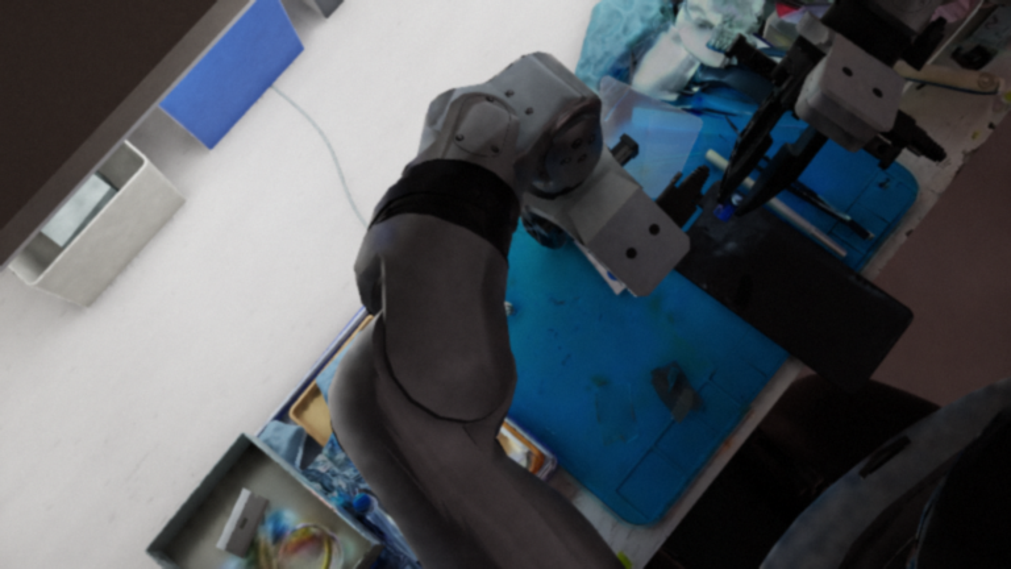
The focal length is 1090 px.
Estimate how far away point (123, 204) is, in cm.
71.7
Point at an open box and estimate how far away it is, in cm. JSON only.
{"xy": [194, 540], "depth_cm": 68.5}
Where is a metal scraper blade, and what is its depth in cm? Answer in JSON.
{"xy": [241, 538], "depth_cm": 68.0}
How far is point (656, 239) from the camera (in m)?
0.62
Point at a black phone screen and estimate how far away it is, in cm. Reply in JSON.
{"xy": [799, 287], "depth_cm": 71.6}
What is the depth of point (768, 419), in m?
1.07
